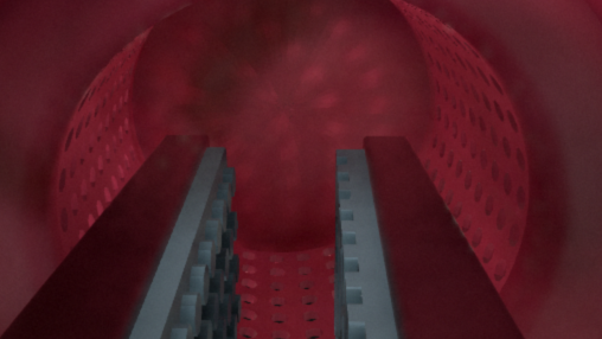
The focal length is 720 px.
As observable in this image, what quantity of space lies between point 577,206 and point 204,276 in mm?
46

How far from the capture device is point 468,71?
98 millimetres

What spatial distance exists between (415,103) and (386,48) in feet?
0.039

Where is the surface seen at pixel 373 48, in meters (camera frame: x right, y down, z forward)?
(0.013, -0.022, 0.128)

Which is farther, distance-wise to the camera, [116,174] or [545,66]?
[116,174]

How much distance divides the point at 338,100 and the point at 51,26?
0.225ft

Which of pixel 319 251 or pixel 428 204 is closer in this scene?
pixel 428 204

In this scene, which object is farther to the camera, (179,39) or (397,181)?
(179,39)

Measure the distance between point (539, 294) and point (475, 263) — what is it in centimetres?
3.9

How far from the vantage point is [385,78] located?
0.130 m

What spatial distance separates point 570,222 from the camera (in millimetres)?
83

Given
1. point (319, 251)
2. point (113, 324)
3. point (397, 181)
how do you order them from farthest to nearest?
point (319, 251) > point (397, 181) > point (113, 324)

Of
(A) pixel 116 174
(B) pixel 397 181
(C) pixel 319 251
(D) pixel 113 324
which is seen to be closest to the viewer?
(D) pixel 113 324

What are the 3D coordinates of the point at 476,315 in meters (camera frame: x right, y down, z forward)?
(0.011, 0.009, 0.046)

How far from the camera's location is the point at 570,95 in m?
0.076

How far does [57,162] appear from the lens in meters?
0.082

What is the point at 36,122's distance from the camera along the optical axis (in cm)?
7.4

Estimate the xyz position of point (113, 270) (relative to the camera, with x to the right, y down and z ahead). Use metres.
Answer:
(-0.013, 0.007, 0.051)

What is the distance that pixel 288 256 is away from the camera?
13.6 centimetres

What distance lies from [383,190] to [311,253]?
0.074 metres

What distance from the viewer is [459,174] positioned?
11.7cm

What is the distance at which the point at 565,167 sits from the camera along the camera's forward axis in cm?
8.0

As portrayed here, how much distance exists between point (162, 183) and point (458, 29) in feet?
0.114
